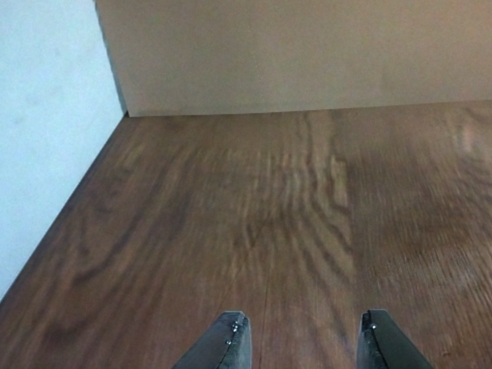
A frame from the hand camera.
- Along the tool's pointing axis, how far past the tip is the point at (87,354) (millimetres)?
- about 264 mm
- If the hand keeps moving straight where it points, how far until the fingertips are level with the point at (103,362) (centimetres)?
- about 25.5 cm
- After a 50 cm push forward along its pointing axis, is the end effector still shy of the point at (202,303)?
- no
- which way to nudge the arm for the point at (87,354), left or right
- left
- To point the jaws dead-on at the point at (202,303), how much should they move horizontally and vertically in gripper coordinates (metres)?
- left by 0.095 m, down by 0.274 m
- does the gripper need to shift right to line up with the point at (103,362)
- no
